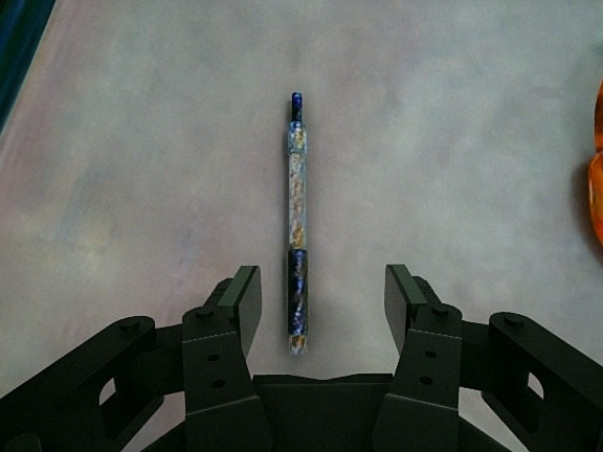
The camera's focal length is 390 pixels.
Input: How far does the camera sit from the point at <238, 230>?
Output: Estimated at 8.4 inches.
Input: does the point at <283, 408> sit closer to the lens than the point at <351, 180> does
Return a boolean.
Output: True
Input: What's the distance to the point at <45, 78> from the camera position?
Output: Roughly 8.9 inches from the viewpoint.
